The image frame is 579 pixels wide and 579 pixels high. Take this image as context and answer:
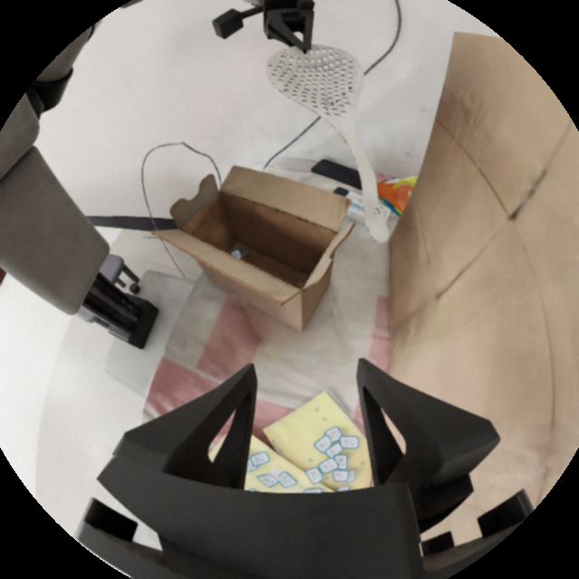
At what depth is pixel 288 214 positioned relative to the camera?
31.0 cm

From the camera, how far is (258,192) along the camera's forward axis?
1.060 ft

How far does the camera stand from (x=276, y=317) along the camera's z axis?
1.242 feet

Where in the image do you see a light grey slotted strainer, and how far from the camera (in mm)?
(380, 232), 196 mm

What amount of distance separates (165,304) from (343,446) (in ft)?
2.342

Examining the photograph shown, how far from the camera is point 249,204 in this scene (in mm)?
335

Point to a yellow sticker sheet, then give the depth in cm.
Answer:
(317, 447), 27.7 cm

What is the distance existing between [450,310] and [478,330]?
5.7cm

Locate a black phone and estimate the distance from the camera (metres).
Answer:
(343, 176), 0.558 metres

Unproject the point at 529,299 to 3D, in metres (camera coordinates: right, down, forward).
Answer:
(0.158, 0.007, 0.089)

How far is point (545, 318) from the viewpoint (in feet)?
0.238

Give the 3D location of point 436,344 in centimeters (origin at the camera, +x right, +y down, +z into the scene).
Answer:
(16.5, 6.2, 21.3)

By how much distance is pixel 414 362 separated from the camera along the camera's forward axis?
25.5 centimetres

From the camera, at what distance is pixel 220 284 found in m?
0.408

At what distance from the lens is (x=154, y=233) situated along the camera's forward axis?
0.848 feet

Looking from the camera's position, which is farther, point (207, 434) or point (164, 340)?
point (164, 340)

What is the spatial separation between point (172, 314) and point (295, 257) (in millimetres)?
540

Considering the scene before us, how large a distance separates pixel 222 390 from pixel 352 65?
0.375 m

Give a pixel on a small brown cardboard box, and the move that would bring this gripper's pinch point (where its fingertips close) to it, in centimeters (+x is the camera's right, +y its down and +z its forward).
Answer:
(264, 215), offset (-4.7, -15.6, 22.6)

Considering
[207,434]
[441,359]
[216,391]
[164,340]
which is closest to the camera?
[207,434]

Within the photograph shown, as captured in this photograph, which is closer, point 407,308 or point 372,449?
point 372,449
